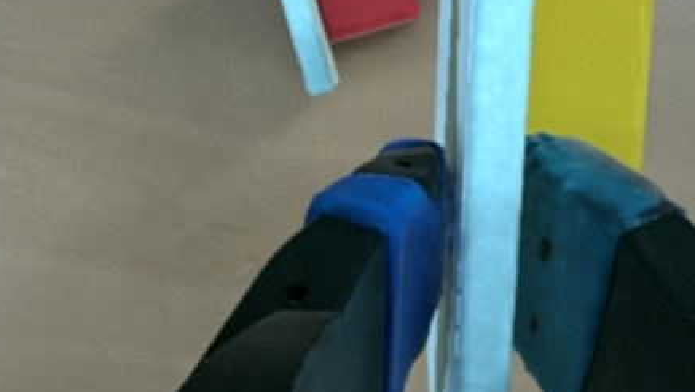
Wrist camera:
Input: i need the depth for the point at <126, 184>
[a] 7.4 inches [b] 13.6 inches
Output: b
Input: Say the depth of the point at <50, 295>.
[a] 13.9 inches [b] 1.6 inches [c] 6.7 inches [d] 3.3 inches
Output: a
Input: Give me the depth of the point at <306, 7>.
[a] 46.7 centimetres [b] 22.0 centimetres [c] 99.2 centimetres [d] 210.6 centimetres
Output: b
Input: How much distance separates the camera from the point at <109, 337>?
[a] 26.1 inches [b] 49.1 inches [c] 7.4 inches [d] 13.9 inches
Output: d
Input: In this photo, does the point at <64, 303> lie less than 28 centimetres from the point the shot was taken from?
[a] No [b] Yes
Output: a
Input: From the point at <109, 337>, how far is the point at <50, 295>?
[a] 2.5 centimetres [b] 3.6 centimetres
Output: a
